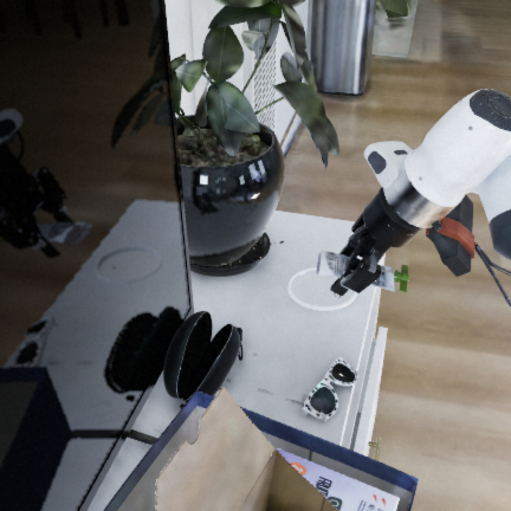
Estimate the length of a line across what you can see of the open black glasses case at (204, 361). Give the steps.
Physical span ≈ 9.1 cm
Edges: (170, 344), (228, 373)
Span in the image = √((228 - 170)² + (373 - 344)²) = 65 px
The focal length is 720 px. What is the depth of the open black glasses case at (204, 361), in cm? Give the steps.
Distance from the camera = focal length × physical span / span in the image = 720 × 9.1 / 65 = 100.8 cm
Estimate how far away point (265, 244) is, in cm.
131.8
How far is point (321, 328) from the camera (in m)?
1.142
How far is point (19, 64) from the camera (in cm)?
57.9
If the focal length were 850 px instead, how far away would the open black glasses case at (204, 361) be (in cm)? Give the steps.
Distance from the camera = focal length × physical span / span in the image = 850 × 9.1 / 65 = 119.0 cm
